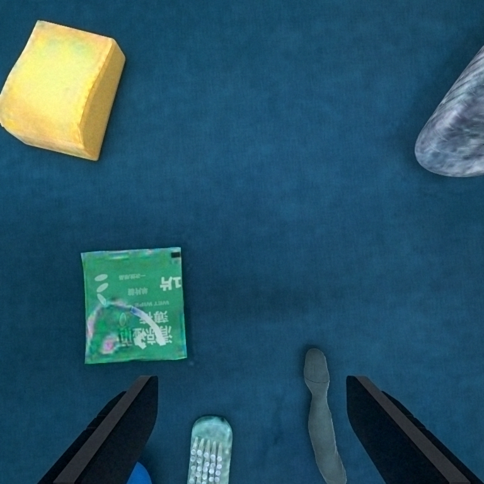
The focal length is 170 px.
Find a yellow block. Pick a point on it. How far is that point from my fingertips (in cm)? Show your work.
Where the fingertips would meet: at (251, 385), depth: about 8.3 cm
Yellow block: at (76, 64), depth: about 14.1 cm
Ahead = object depth - fingertip depth = 14.1 - 8.3 = 5.8 cm
Right of the fingertips: about -14.2 cm
Down from the fingertips: about -21.7 cm
Total distance = sqrt(ahead^2 + right^2 + down^2) = sqrt(5.8^2 + (-14.2)^2 + (-21.7)^2) = 26.6 cm
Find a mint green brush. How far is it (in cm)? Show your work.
Location: (206, 453)
Edges: (190, 449), (231, 452)
Apparent size = sqrt((231 - 190)^2 + (452 - 449)^2) = 41 px
Actual size: about 3.5 cm
Depth = focal length * actual size / apparent size = 170 * 3.5 / 41 = 14.5 cm
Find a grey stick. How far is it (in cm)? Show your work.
Location: (321, 445)
Edges: (309, 432), (333, 428)
Apparent size = sqrt((333 - 309)^2 + (432 - 428)^2) = 24 px
Actual size: about 2.0 cm
Depth = focal length * actual size / apparent size = 170 * 2.0 / 24 = 14.2 cm
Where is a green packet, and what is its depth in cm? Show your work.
Location: (143, 295)
Edges: (130, 249), (135, 360)
Apparent size = sqrt((135 - 130)^2 + (360 - 249)^2) = 111 px
Actual size: about 9.9 cm
Depth = focal length * actual size / apparent size = 170 * 9.9 / 111 = 15.2 cm
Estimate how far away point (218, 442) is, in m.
0.147
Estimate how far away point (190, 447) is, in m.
0.148
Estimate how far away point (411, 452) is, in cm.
4.7
